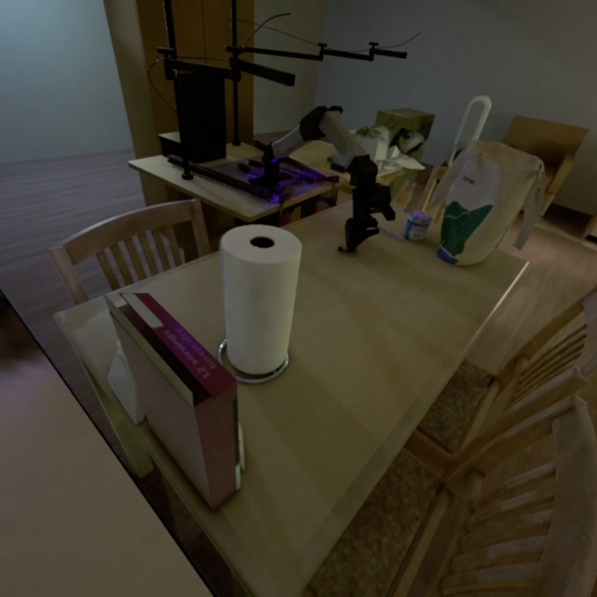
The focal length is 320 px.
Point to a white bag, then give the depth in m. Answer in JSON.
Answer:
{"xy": [497, 199], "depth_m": 0.959}

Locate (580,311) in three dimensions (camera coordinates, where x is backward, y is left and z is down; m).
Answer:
(-0.948, -0.827, 0.038)

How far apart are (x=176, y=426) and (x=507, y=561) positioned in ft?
4.408

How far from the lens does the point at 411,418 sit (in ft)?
2.089

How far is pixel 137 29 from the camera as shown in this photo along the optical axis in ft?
5.574

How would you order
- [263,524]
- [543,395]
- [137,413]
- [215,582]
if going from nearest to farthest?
[263,524], [137,413], [543,395], [215,582]

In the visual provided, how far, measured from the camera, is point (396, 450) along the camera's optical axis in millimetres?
587

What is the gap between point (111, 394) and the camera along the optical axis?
618 mm

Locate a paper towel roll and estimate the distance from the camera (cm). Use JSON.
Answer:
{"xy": [271, 295], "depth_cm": 54.2}

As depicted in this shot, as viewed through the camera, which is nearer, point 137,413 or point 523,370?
point 137,413

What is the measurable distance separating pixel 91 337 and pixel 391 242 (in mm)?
995

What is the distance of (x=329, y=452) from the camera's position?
56.8 cm

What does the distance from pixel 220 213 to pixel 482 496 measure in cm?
247.1

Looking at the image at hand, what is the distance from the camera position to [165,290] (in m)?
0.868

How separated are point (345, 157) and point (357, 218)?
0.186 metres

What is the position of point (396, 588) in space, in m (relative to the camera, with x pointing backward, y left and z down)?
(-0.717, -0.218, 0.645)

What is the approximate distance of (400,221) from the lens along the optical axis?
4.495 ft

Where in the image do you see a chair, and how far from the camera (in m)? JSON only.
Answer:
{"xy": [182, 211], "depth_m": 1.072}

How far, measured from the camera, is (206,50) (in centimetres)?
195.6

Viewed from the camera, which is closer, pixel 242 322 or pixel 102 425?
pixel 242 322
